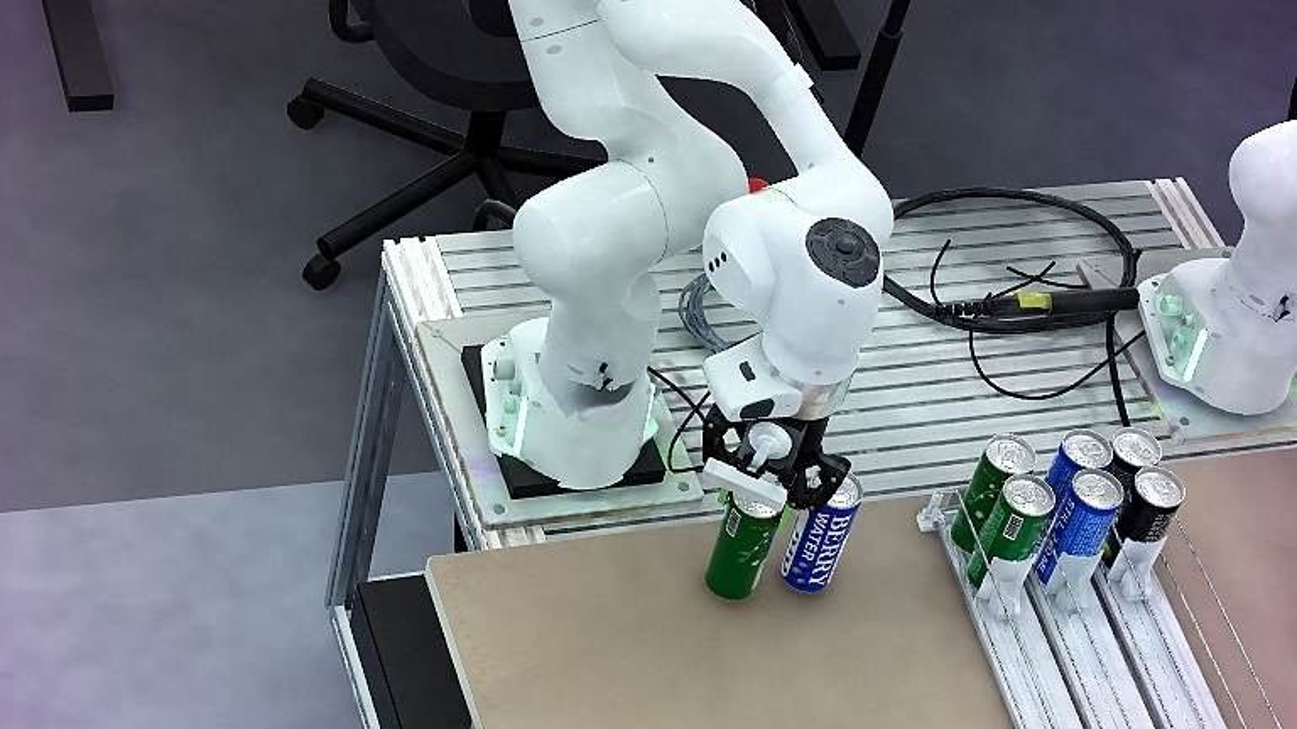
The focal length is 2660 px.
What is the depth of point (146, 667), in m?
3.49
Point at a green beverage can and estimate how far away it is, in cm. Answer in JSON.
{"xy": [732, 581], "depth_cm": 255.5}
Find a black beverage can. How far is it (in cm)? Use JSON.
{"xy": [1144, 520], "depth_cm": 263.1}
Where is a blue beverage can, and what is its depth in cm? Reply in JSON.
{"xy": [1101, 493], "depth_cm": 258.5}
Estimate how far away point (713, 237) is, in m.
2.34
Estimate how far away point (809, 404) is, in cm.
234.6
